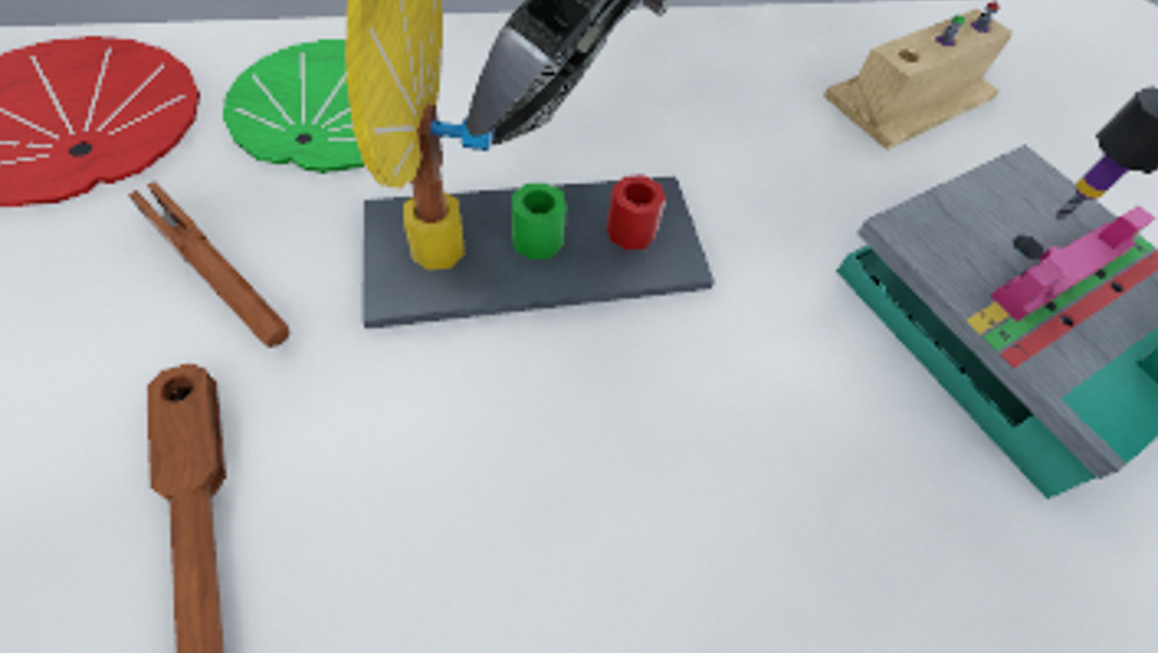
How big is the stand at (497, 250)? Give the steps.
Physical size ≈ 21.7 cm
Endpoints: (364, 264), (694, 231)
Apparent size = sqrt((694 - 364)^2 + (264 - 231)^2) = 332 px
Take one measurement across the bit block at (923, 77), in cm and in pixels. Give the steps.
Physical size ≈ 15.8 cm
Endpoints: (846, 116), (1013, 33)
Apparent size = sqrt((1013 - 846)^2 + (116 - 33)^2) = 186 px
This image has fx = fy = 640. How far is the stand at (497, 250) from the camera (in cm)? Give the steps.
Distance from the camera = focal length * physical size / apparent size = 640 * 21.7 / 332 = 41.8 cm
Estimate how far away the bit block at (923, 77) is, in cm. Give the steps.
Distance from the camera = focal length * physical size / apparent size = 640 * 15.8 / 186 = 54.4 cm
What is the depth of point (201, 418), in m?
0.325
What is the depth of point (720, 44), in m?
0.594
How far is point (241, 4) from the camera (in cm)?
177.4
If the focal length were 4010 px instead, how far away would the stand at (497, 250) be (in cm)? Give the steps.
Distance from the camera = focal length * physical size / apparent size = 4010 * 21.7 / 332 = 262.1 cm
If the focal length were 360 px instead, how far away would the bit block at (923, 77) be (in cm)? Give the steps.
Distance from the camera = focal length * physical size / apparent size = 360 * 15.8 / 186 = 30.6 cm
